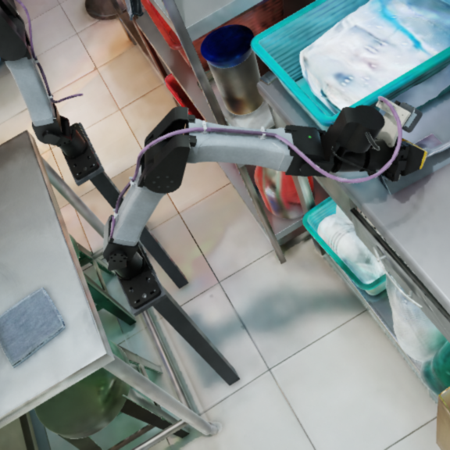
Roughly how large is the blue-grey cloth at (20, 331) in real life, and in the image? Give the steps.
Real size: about 14.4 cm
Opposite edges: (0, 346), (55, 306)
Apparent size = sqrt((55 - 0)^2 + (346 - 306)^2) = 68 px
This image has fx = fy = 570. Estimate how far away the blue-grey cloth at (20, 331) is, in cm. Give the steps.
Distance = focal length * real size / apparent size = 570 * 14.4 / 68 = 120.7 cm
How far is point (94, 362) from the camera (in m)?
1.17
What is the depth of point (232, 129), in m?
0.93
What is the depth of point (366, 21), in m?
1.26
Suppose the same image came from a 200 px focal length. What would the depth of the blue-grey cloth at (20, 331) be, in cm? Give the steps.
Distance = focal length * real size / apparent size = 200 * 14.4 / 68 = 42.4 cm
